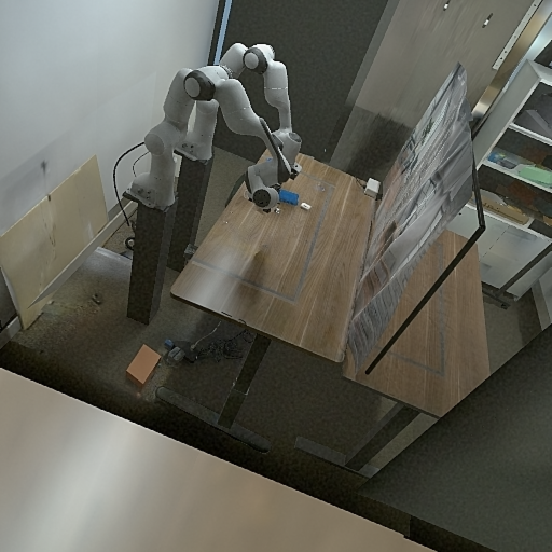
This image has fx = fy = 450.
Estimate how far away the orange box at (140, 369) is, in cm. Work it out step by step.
Physical span ≈ 20.6 cm
Opposite edges: (132, 382), (153, 350)
Span in pixels = √((153 - 132)² + (382 - 350)²) = 38 px
Distance from the camera = focal length × physical span / span in pixels = 450 × 20.6 / 38 = 243.9 cm
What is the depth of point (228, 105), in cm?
163.5
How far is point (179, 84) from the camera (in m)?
1.696
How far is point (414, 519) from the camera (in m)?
2.335
